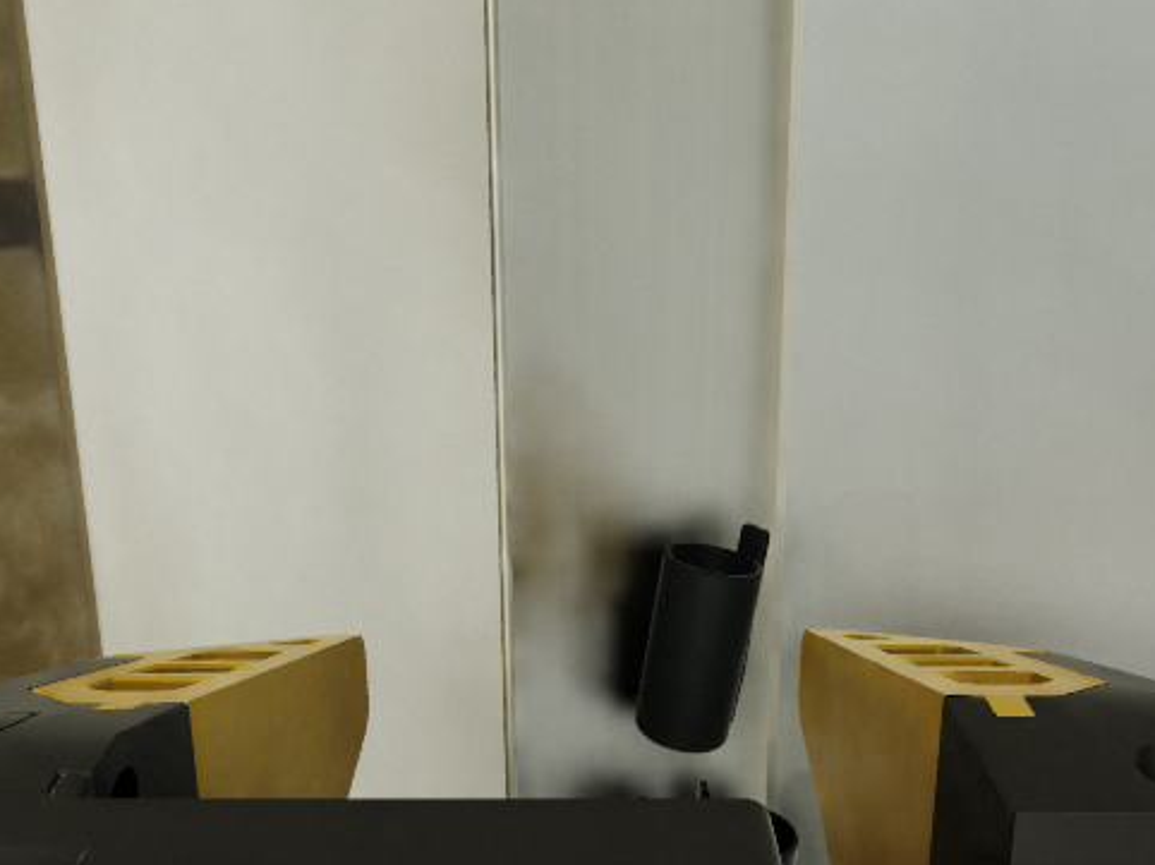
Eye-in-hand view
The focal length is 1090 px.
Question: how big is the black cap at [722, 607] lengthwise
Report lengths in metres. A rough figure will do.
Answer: 0.03 meters

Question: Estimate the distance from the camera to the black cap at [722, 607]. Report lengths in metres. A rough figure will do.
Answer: 0.17 meters

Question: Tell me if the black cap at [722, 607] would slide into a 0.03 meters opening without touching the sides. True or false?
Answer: true

